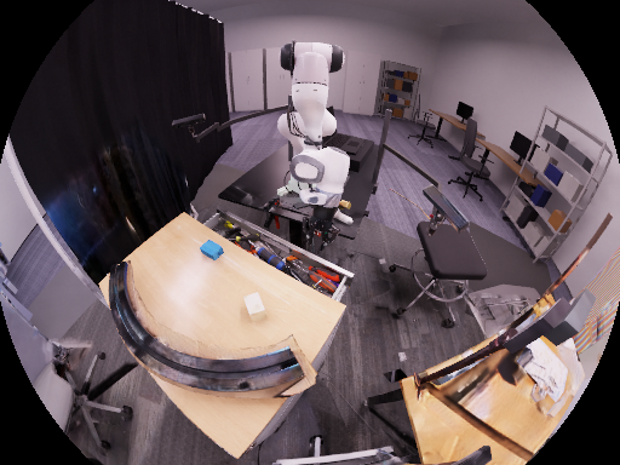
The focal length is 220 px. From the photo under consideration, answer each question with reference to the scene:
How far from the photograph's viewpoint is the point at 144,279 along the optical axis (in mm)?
544

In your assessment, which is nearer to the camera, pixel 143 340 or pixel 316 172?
pixel 143 340

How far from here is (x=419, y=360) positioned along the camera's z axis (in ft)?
3.78

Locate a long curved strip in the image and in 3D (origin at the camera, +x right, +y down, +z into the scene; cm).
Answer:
[279,361], at (-5.8, 24.2, 35.8)

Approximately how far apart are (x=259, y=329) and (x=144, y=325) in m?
0.29

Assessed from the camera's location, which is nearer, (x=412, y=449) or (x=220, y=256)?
(x=220, y=256)

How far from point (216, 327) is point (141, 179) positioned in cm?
122.1

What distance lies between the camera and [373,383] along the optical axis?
1067 millimetres

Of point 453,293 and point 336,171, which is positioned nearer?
point 336,171

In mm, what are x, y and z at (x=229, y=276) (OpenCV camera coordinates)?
(-228, 125, 583)

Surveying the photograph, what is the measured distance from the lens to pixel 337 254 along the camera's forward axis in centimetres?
181.1

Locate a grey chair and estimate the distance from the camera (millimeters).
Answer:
(98, 356), 868 millimeters

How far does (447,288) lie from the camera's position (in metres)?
1.56

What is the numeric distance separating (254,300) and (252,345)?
10.8cm

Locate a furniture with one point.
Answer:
[277,244]

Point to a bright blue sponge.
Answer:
[214, 253]

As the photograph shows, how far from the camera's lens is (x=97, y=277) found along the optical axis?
2.351 feet

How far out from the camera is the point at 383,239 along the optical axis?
1.97m

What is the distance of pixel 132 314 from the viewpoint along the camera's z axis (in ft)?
1.27

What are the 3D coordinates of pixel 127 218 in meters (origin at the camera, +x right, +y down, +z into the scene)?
(-1.112, -0.085, 1.007)

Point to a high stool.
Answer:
[440,248]

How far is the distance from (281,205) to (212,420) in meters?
0.91
